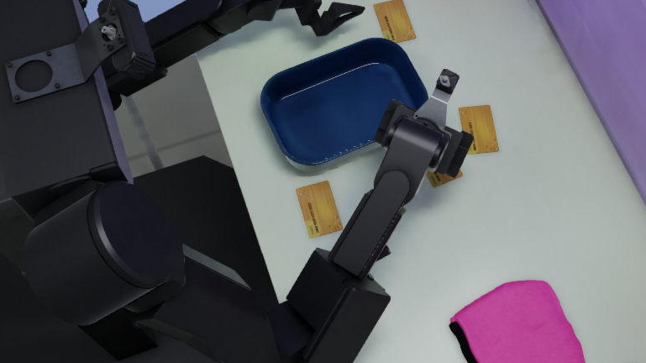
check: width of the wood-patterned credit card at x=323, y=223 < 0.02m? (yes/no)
no

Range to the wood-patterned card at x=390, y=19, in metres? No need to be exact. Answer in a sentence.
Looking through the camera, the wood-patterned card at x=390, y=19 is about 1.6m away.

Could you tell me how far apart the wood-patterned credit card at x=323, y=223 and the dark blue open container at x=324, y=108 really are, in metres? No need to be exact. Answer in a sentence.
A straight line from the wood-patterned credit card at x=323, y=223 to the dark blue open container at x=324, y=108 would be 0.2m long.

